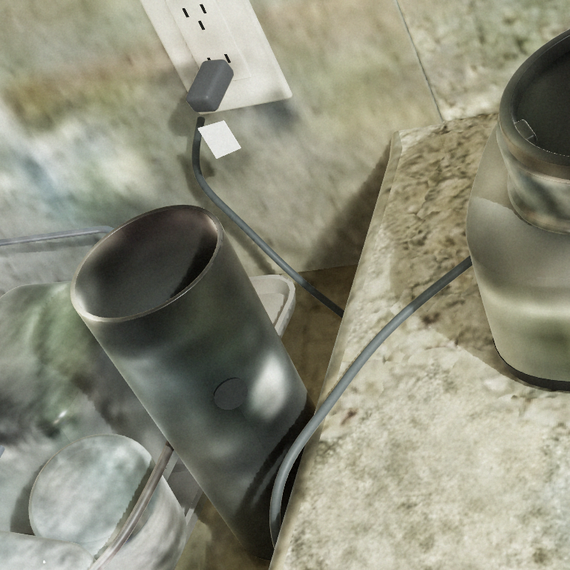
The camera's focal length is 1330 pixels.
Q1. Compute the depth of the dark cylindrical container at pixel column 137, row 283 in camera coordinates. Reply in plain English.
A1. Its depth is about 73.0 centimeters.

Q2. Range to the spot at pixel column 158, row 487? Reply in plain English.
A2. Roughly 75.7 centimeters.

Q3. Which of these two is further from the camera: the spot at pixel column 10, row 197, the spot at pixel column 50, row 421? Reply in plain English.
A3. It's the spot at pixel column 10, row 197.

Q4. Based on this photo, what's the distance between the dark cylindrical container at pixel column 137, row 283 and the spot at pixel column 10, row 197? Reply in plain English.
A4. It comes to 30.0 centimeters.

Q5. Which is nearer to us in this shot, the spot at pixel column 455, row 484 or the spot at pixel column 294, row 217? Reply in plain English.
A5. The spot at pixel column 455, row 484 sits closer.

